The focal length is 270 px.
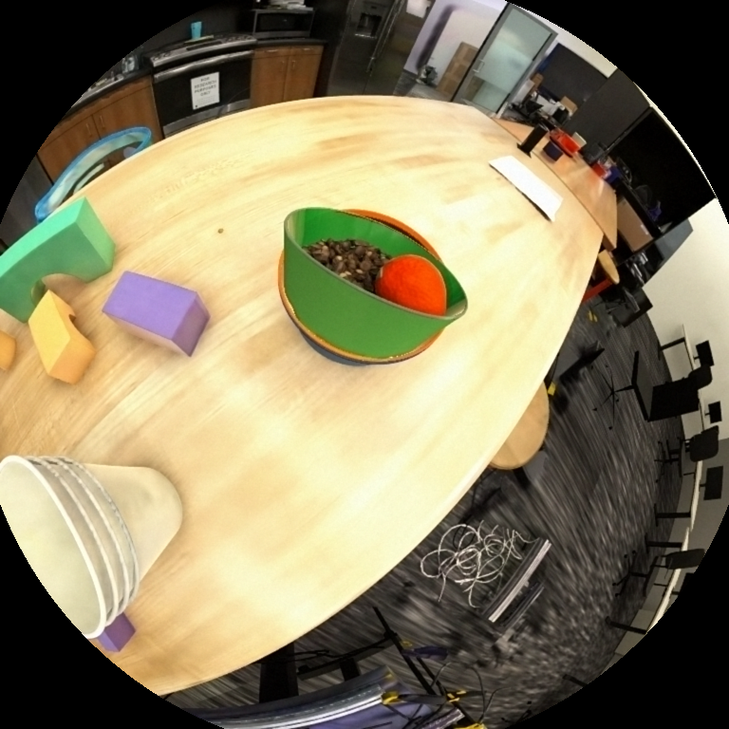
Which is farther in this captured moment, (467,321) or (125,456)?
(467,321)

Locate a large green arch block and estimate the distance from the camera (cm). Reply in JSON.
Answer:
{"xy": [87, 252], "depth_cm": 12.9}

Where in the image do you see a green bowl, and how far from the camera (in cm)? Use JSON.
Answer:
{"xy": [319, 291], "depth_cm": 11.6}

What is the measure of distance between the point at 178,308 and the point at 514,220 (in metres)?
0.452

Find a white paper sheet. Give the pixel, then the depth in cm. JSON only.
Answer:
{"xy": [545, 200], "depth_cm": 41.2}

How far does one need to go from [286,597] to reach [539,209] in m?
0.676

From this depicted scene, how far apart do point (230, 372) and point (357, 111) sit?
0.494 m

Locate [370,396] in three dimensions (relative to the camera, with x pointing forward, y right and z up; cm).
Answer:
(20.3, 0.5, -2.4)

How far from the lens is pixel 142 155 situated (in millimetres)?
205

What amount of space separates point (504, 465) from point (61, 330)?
77.9 cm

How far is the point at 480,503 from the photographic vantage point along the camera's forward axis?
4.046 ft

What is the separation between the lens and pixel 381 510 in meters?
0.182

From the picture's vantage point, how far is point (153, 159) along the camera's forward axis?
0.679ft

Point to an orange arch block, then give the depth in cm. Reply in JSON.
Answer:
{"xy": [67, 362], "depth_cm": 11.8}

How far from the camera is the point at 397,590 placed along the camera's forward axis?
0.995 metres

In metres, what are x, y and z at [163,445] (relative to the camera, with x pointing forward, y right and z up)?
(0.152, -0.146, -0.059)

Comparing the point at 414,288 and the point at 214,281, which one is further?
the point at 214,281

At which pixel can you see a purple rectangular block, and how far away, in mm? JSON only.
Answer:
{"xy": [152, 312], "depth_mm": 138}

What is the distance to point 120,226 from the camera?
0.582 ft

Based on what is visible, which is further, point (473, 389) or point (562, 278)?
point (562, 278)

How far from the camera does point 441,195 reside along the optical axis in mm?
301

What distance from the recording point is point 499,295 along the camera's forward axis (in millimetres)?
273

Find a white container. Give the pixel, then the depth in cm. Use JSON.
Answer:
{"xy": [108, 514], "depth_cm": 6.2}
